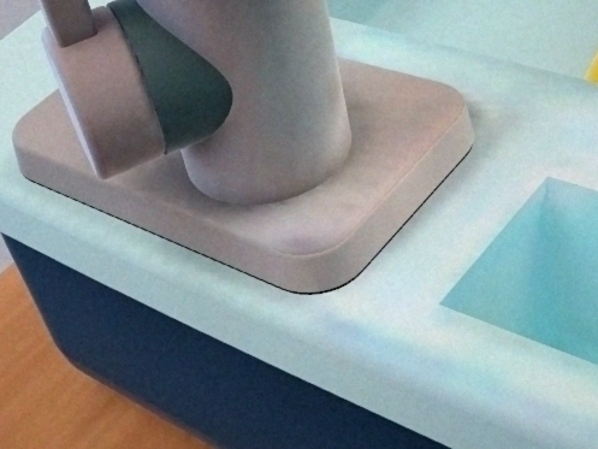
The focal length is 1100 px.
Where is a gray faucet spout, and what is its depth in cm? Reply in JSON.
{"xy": [220, 46], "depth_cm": 15.9}
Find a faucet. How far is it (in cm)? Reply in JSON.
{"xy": [362, 205], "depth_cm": 17.1}
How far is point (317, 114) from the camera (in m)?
0.170
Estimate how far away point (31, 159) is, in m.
0.206
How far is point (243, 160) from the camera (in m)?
0.172
